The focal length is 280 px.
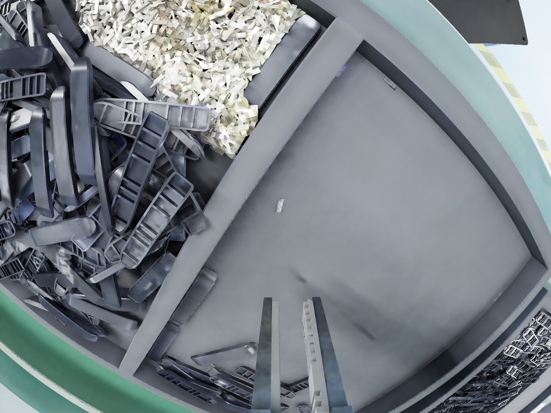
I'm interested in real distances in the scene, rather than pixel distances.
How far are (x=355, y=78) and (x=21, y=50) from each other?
0.17m

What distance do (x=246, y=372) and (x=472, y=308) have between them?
0.635 ft

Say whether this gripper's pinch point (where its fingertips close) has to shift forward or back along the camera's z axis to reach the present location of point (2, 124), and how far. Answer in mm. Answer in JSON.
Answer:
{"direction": "back", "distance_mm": 22}

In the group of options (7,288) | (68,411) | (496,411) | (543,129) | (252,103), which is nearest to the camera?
(252,103)

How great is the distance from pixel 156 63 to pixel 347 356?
0.23 m

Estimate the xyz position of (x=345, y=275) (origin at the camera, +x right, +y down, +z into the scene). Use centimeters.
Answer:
(4.3, 4.2, 16.6)

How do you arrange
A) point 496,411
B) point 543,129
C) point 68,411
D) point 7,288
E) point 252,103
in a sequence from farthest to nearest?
1. point 543,129
2. point 68,411
3. point 496,411
4. point 7,288
5. point 252,103

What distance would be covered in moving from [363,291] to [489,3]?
0.80m

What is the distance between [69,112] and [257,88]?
0.09m

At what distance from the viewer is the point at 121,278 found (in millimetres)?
170

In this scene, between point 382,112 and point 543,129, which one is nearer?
point 382,112

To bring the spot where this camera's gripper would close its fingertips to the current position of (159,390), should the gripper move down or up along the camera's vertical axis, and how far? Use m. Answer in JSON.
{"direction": "down", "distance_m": 0.112}

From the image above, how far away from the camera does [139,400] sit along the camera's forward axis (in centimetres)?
26.2

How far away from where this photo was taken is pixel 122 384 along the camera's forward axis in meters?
0.25

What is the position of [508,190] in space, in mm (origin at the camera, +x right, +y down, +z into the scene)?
(132, -9, 121)

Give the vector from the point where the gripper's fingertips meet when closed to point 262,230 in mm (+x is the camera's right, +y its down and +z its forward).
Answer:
(-14, -32, 36)

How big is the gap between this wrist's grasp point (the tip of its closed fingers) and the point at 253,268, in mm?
51

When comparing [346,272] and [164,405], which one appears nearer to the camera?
[346,272]

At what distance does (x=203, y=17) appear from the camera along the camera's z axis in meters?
0.11

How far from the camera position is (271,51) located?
116 millimetres

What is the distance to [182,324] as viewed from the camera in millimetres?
178

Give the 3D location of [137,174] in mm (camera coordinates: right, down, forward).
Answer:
(-60, -14, 111)

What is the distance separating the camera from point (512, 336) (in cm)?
17.4

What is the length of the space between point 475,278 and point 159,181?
0.22 meters

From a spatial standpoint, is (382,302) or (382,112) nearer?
(382,112)

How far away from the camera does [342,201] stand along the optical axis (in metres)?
0.15

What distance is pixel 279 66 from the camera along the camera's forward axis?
0.391ft
